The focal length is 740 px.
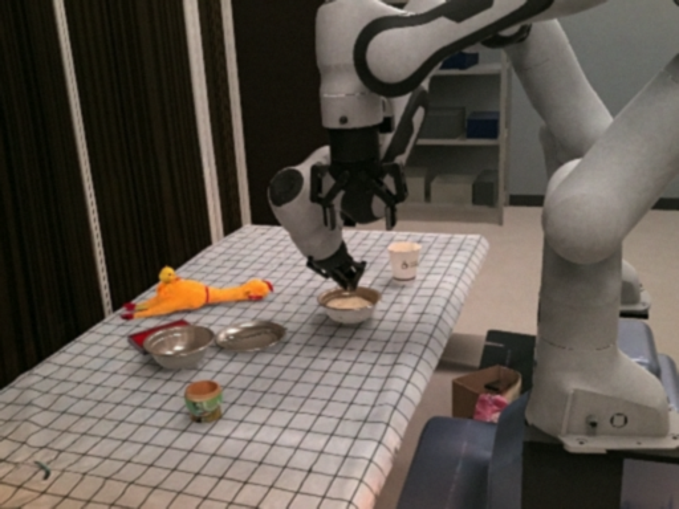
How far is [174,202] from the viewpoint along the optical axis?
2246 mm

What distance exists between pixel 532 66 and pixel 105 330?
100.0 centimetres

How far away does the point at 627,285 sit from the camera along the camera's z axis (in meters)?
1.489

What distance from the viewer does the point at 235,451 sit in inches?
43.16

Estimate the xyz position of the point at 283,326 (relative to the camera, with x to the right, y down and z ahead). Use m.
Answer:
(-0.116, 0.148, 1.517)

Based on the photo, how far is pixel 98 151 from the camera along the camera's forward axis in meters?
1.959

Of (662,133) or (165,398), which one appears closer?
(662,133)

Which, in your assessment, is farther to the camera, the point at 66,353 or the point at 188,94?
the point at 188,94

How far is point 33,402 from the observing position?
1.257m

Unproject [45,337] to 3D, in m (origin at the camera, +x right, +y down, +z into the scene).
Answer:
(-0.709, 0.200, 1.786)

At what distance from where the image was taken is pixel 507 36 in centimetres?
127.4

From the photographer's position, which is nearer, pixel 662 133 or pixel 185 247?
pixel 662 133

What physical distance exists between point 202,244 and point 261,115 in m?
0.901

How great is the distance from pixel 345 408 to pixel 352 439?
3.54 inches

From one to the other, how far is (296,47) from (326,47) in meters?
2.136

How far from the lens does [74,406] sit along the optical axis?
1.247 m

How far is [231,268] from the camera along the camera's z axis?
1880mm
